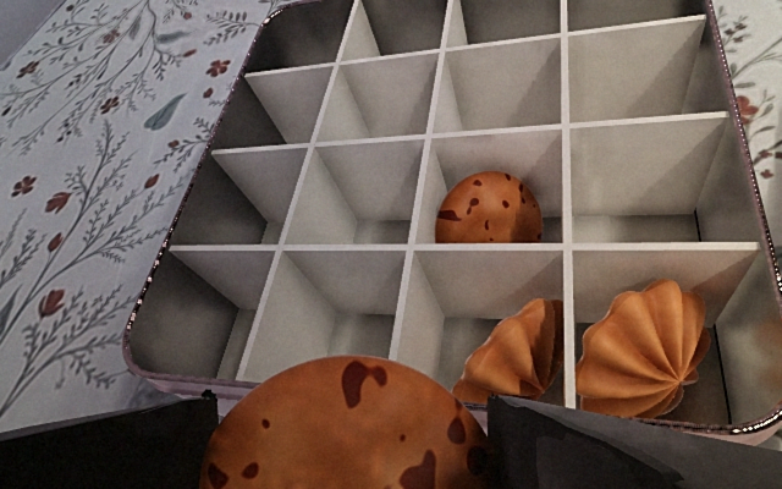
What is the separation between the fingertips and the orange flower cookie at pixel (x=644, y=327) in m?
=> 0.09 meters.
